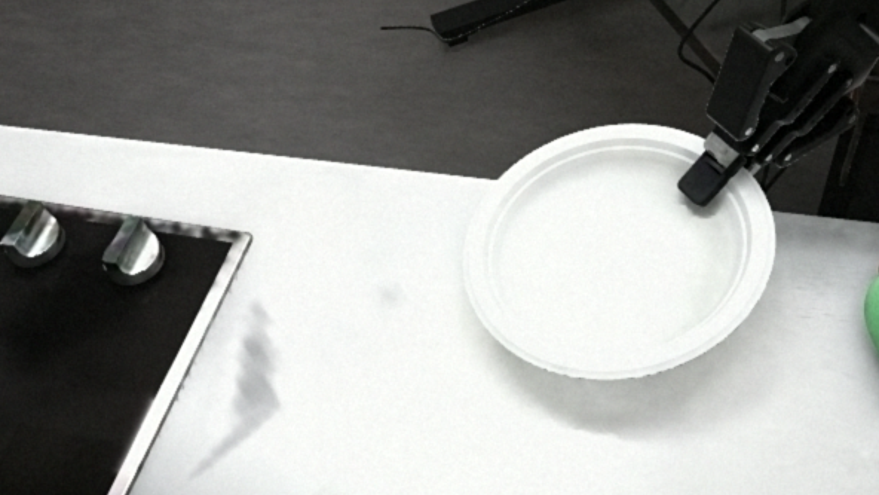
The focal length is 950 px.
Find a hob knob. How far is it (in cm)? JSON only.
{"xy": [122, 256], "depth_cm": 60.7}
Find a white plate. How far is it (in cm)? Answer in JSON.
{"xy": [627, 268], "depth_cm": 54.7}
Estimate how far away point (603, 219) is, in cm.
57.1
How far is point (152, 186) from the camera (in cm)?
68.4
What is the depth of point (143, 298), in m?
0.617
